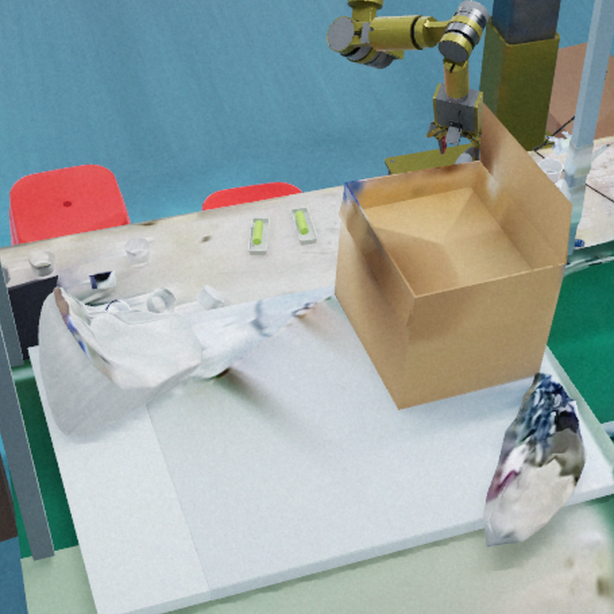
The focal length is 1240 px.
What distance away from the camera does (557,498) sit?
2.020m

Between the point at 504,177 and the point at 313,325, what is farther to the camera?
the point at 313,325

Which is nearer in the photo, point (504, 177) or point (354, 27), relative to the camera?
point (504, 177)

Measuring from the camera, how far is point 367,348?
89.54 inches

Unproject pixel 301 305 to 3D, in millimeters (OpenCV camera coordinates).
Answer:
(-10, -3, 2374)

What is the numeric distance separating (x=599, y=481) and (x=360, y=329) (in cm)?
50.7

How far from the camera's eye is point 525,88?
3.022m

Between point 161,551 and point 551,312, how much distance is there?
767mm

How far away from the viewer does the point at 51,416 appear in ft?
7.143

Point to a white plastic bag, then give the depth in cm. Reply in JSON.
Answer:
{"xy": [91, 369], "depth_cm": 206.2}

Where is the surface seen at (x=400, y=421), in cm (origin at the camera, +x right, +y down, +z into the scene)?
(16.2, 19.9, 216.5)

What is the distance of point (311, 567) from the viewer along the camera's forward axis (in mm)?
1963

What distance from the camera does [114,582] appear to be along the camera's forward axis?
6.341 feet

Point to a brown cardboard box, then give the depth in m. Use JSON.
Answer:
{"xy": [423, 317], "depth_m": 2.040}

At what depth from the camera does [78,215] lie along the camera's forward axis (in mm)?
3059

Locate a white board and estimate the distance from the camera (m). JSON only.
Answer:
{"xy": [320, 471], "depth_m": 2.087}

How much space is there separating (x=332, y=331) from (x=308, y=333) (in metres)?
0.046

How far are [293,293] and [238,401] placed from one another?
0.962 ft

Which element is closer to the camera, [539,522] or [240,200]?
[539,522]

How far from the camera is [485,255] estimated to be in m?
2.175
